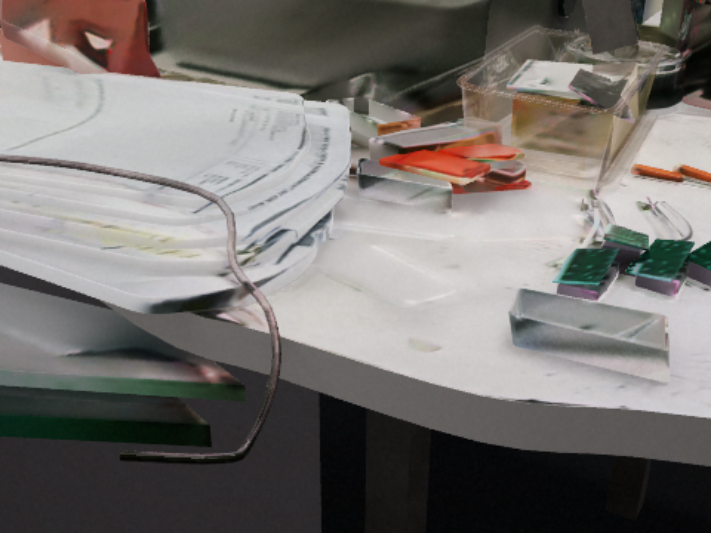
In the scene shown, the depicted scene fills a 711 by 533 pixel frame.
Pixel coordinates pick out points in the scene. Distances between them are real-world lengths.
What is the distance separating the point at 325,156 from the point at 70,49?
27.1 cm

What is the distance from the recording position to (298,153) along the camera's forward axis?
566 millimetres

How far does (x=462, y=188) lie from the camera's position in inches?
23.43

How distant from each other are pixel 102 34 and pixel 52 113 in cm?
13.3

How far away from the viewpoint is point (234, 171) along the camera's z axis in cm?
53.8

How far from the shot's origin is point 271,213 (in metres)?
0.51

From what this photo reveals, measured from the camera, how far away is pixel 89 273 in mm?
476

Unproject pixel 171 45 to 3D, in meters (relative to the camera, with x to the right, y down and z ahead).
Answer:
(-0.168, -0.202, 0.827)

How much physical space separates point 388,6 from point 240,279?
0.32m

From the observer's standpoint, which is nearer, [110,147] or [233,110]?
[110,147]

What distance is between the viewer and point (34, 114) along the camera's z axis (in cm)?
63.0

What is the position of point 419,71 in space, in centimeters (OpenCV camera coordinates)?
(4.8, -14.7, 69.2)

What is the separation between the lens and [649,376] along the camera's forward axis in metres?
0.41

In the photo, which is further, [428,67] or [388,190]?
[428,67]

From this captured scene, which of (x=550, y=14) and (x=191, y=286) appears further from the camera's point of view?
(x=550, y=14)

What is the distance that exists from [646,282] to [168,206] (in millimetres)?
260

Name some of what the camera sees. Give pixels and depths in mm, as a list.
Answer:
- grey driver case (553, 314): 450 mm
- white sheets (107, 208): 502 mm

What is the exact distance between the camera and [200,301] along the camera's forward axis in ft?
1.51
